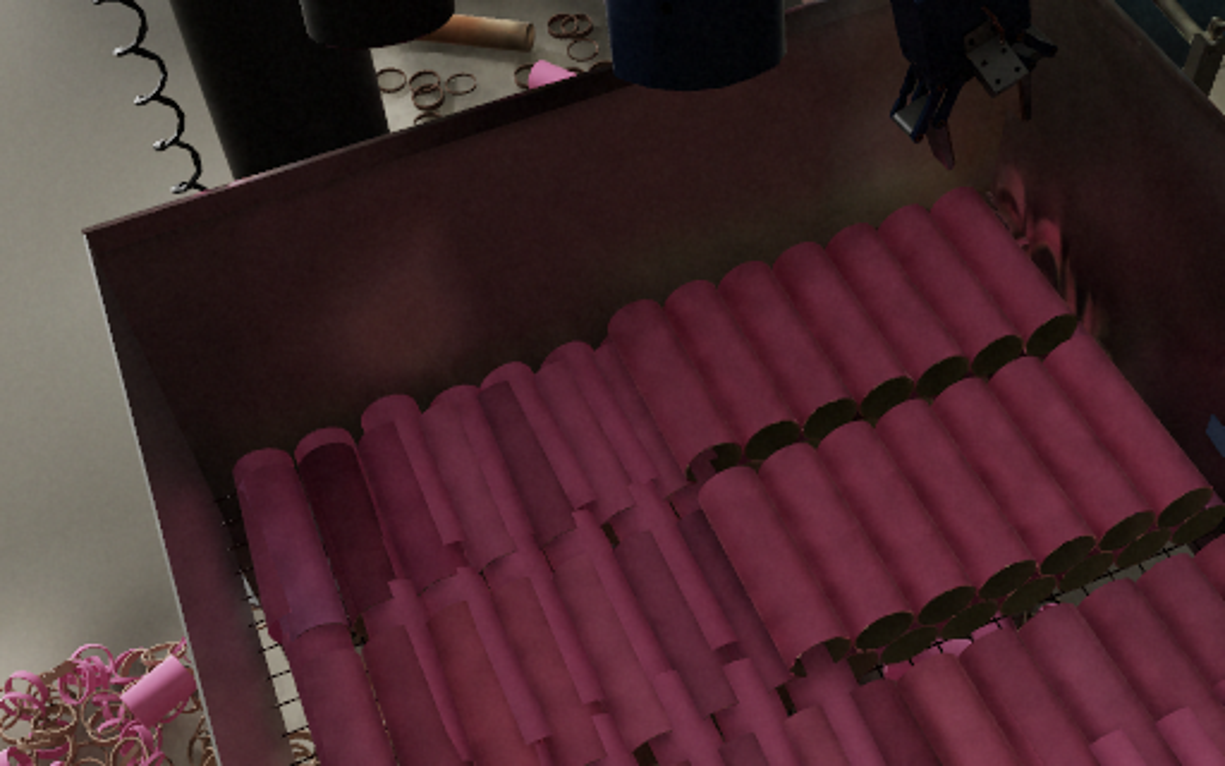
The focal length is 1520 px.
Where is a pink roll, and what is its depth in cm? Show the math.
Position in the image: (1080, 570)
Edges: (1059, 588), (1112, 552)
Apparent size = sqrt((1112 - 1059)^2 + (588 - 552)^2) = 64 px
Actual size ≈ 5.2 cm
Distance = focal length * actual size / apparent size = 1520 * 5.2 / 64 = 123.5 cm
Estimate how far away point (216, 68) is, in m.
1.308
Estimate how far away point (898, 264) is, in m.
1.359
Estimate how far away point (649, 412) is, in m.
1.321
